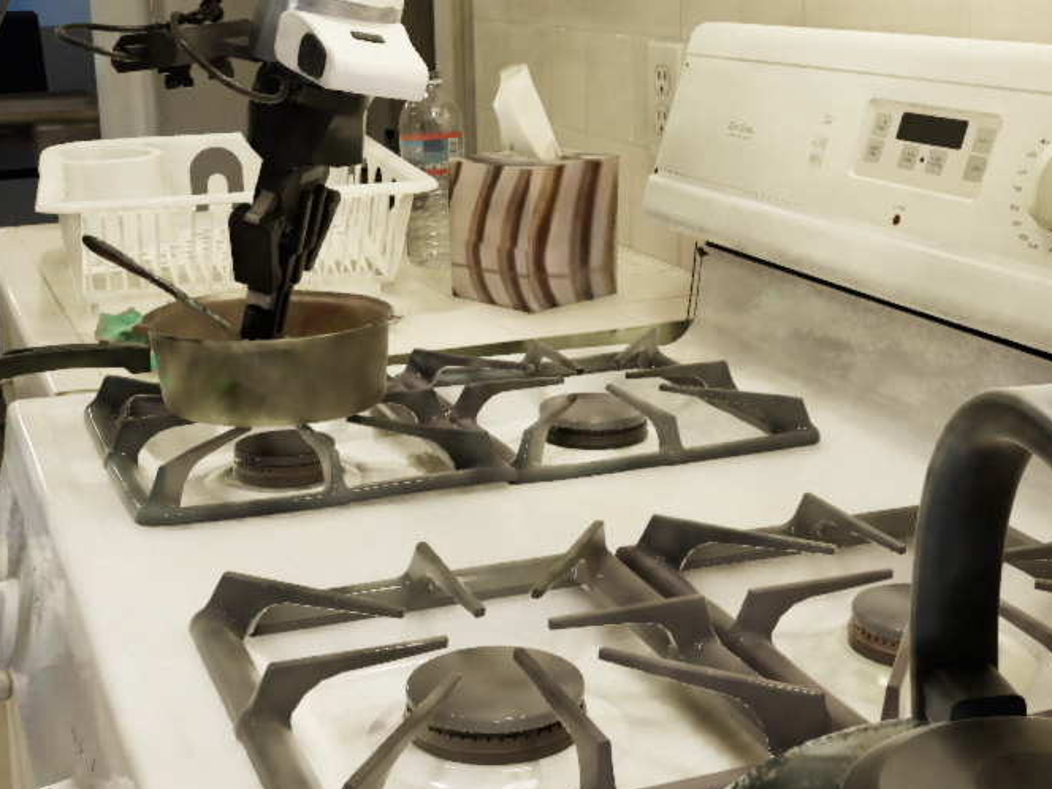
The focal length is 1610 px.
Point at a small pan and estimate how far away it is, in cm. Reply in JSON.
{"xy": [232, 387], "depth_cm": 100.5}
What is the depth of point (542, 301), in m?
1.43
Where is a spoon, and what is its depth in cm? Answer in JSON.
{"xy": [102, 246], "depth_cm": 108.4}
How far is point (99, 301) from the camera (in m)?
1.44
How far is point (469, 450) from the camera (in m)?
1.01
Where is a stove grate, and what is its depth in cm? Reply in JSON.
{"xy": [270, 737], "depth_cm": 66.0}
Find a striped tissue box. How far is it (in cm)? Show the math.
Position in the image: (529, 205)
Endpoints: (450, 233), (617, 229)
Size in the image = sqrt((617 - 450)^2 + (233 - 229)^2) = 167 px
Physical size: about 15.3 cm
Depth = focal length * physical size / size in the image = 1610 * 15.3 / 167 = 147.5 cm
